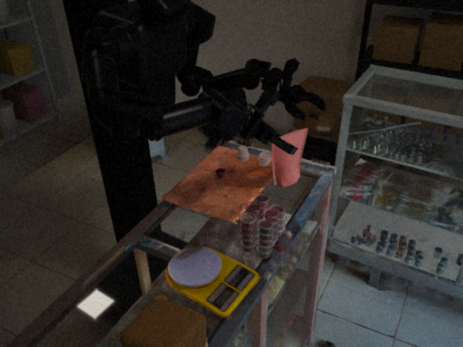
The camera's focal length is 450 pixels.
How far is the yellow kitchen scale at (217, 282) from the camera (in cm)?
125.7
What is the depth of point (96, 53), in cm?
124.5
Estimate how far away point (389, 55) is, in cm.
280.9
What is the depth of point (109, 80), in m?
1.19
